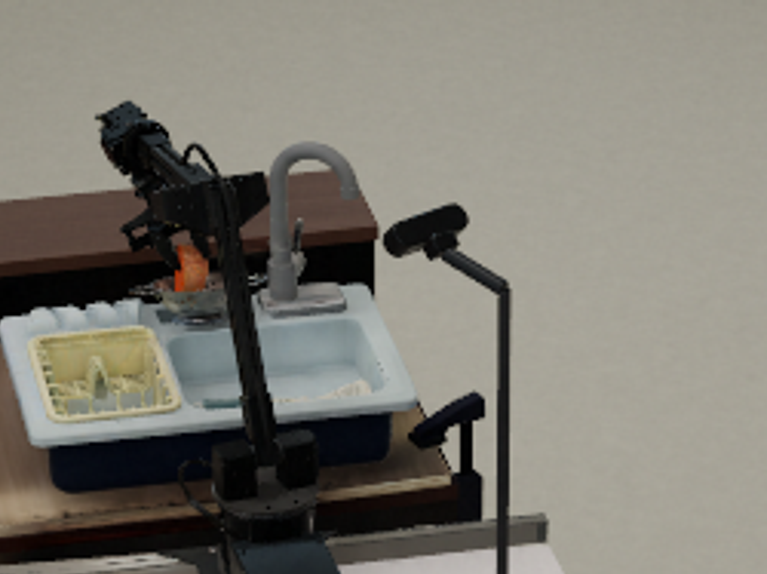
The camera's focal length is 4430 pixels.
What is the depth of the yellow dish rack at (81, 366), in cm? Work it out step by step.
Real size ~ 13.3 cm
Opposite edges: (37, 381), (168, 367)
Apparent size = sqrt((168 - 37)**2 + (381 - 367)**2) = 132 px
Depth = focal length * real size / apparent size = 4430 * 13.3 / 132 = 446.4 cm
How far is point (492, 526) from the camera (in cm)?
439.7
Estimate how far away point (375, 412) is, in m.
4.395
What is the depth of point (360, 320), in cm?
455.5
